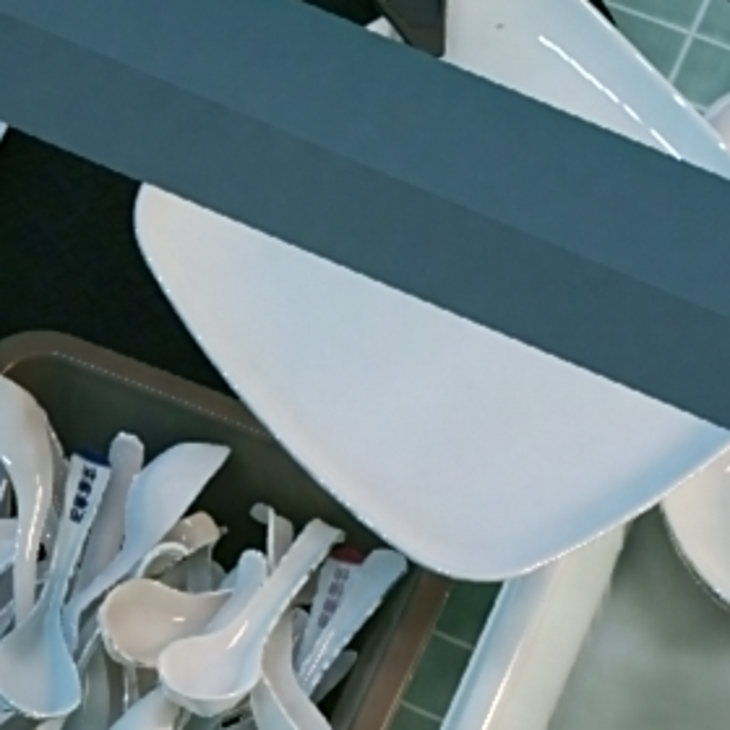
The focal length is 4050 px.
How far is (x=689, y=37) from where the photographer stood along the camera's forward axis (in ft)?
6.587

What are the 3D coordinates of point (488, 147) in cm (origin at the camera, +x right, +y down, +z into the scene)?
(2.8, -5.0, 93.5)

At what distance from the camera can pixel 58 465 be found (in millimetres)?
1775

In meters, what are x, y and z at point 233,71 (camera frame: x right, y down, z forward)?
(-0.030, -0.068, 0.938)

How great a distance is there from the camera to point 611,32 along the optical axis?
1.712m

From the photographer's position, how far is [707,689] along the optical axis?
5.957ft

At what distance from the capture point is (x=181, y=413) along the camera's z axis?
5.810 feet

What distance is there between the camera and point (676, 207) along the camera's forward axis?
932 mm

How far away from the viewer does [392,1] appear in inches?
66.92

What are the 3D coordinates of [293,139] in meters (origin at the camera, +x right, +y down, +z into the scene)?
(-0.016, -0.052, 0.933)

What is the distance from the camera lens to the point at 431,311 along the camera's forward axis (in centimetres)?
165.4

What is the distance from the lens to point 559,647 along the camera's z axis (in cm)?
174.9
